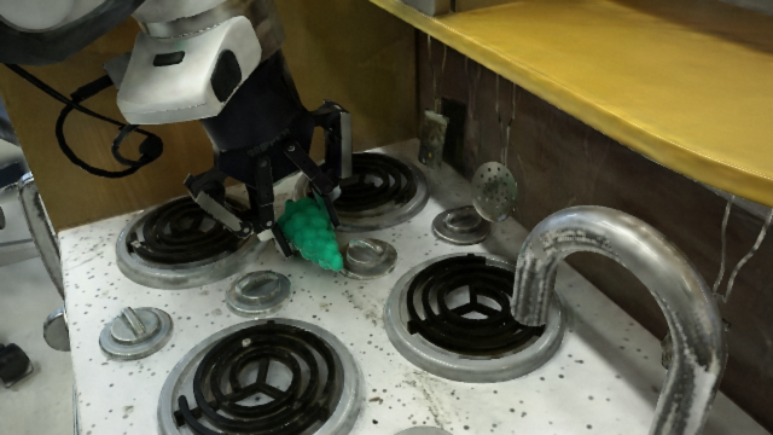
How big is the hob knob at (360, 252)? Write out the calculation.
Physical span: about 3.5 cm
Endpoints: (346, 252), (387, 252)
Span in the image = 387 - 346 = 41 px
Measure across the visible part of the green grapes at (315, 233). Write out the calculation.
Physical span: about 3.6 cm
Endpoints: (293, 246), (330, 225)
Span in the image = sqrt((330 - 293)^2 + (246 - 225)^2) = 43 px
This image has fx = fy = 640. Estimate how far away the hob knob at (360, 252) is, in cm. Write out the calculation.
Distance = focal length * physical span / span in the image = 640 * 3.5 / 41 = 54.6 cm
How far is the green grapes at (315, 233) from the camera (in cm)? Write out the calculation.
Distance = focal length * physical span / span in the image = 640 * 3.6 / 43 = 53.6 cm
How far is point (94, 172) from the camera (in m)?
0.488
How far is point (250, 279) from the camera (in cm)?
50.4
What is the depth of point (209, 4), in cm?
38.2
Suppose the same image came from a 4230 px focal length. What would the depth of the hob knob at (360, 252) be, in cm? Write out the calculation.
Distance = focal length * physical span / span in the image = 4230 * 3.5 / 41 = 361.1 cm
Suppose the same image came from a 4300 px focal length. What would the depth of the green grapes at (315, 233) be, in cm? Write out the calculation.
Distance = focal length * physical span / span in the image = 4300 * 3.6 / 43 = 360.0 cm
